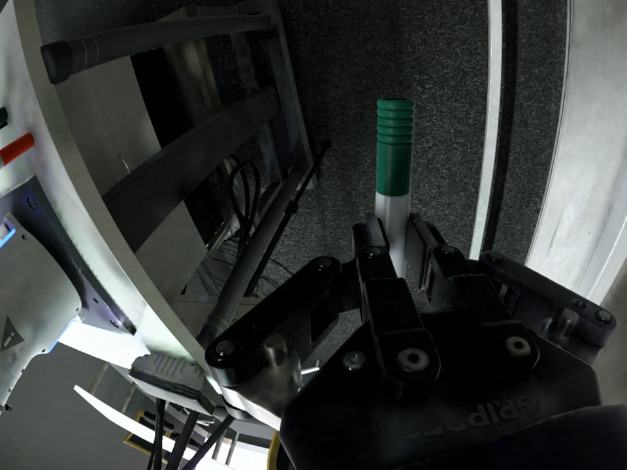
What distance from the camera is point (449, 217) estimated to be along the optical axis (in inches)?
38.05

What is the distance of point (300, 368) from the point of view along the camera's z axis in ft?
0.269

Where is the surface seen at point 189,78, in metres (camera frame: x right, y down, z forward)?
(-0.283, -0.342, 0.596)

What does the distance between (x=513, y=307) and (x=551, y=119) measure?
0.909m

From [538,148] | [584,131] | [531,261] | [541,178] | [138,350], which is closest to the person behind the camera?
[584,131]

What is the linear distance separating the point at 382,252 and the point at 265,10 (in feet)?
2.684

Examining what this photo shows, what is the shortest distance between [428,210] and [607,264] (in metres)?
0.805

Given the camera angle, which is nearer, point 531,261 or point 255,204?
point 531,261

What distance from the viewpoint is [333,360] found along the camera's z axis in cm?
7.3

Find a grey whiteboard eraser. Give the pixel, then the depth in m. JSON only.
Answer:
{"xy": [157, 378], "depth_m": 0.373}

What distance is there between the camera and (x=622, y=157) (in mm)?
152

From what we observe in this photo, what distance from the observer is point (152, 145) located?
51.5cm

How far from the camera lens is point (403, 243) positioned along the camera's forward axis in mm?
146

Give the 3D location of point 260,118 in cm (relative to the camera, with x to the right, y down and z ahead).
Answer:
(-13.6, -28.6, 72.8)

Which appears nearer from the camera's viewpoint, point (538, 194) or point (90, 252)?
point (90, 252)

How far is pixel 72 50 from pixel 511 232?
3.921 feet

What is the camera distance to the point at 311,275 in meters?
0.103

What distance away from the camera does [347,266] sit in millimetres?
116
